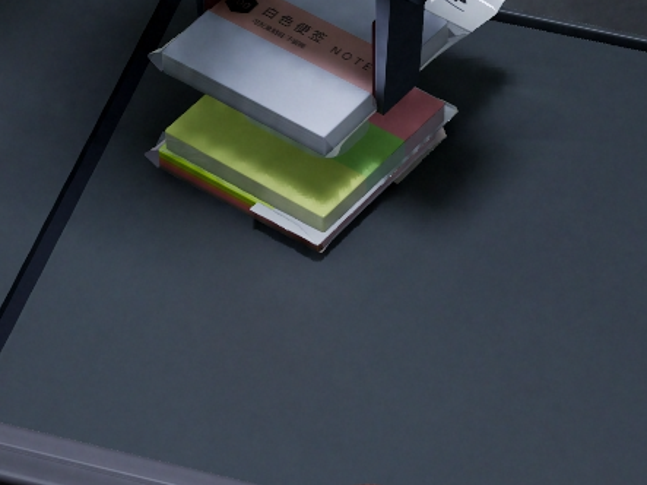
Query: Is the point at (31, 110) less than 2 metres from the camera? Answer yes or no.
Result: yes
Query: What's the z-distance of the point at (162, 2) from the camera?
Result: ~1.47 metres
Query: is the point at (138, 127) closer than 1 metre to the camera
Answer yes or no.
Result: no
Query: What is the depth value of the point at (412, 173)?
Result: ~1.39 metres
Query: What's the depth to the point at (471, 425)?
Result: ~1.30 metres
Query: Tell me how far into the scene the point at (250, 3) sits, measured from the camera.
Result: ~1.37 metres
